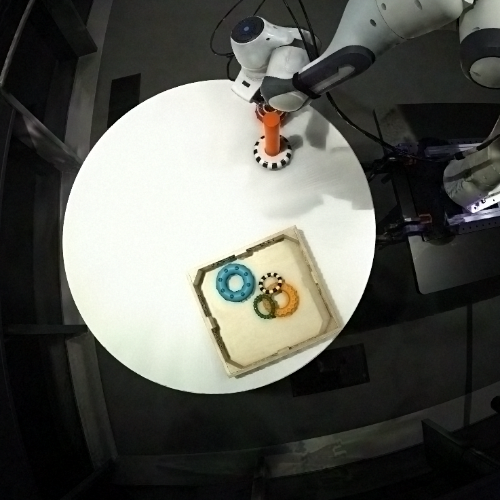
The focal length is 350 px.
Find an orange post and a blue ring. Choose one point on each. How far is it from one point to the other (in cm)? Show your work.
Orange post: pixel (276, 150), depth ≈ 90.0 cm
Blue ring: pixel (229, 294), depth ≈ 82.9 cm
Gap across the image ≈ 38.4 cm
Depth gap = 90.0 - 82.9 = 7.1 cm
Straight-line distance = √(gap across the image² + depth gap²) = √(38.4² + 7.1²) = 39.1 cm
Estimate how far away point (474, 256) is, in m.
0.95
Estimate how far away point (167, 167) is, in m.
0.93
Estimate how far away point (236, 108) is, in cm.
98.2
